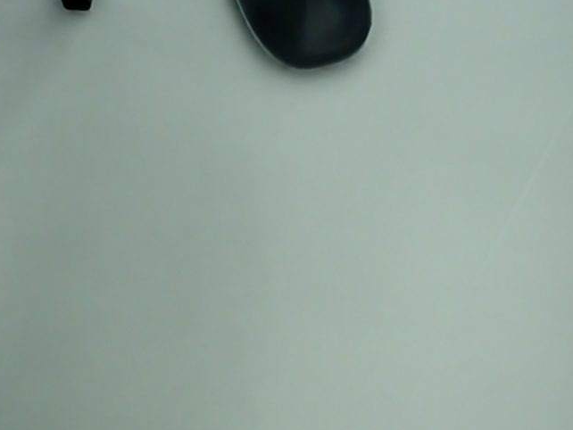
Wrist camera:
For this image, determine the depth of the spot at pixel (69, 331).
Approx. 0.340 meters.
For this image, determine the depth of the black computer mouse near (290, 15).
Approx. 0.374 meters.
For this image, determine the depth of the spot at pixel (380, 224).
Approx. 0.358 meters.
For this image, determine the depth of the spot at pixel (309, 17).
Approx. 0.373 meters.
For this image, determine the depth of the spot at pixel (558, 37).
Approx. 0.396 meters.
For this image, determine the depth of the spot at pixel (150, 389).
Approx. 0.331 meters.
